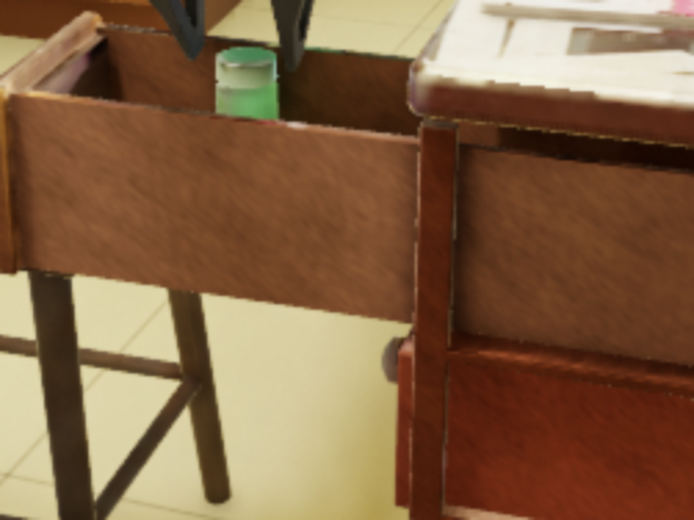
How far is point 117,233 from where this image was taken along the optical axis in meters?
0.81

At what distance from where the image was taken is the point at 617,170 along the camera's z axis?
0.72 metres

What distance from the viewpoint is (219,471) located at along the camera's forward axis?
1.70 m

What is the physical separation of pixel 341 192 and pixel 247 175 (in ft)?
0.15

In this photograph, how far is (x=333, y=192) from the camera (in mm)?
763

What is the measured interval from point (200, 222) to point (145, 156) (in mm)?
40

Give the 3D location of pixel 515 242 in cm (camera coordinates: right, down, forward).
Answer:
(7.4, -0.8, 74.9)

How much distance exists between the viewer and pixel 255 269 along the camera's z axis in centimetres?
79.3

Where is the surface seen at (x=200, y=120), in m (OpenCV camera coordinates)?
(-0.066, -0.063, 0.766)

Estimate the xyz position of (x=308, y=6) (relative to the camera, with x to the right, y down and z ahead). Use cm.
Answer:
(-1.8, -12.0, 80.8)

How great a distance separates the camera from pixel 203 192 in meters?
0.78

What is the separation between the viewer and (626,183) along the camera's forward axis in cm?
72.2

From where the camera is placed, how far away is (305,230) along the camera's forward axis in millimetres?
776

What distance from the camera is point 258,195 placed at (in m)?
0.78

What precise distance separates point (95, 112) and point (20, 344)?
95.2 cm
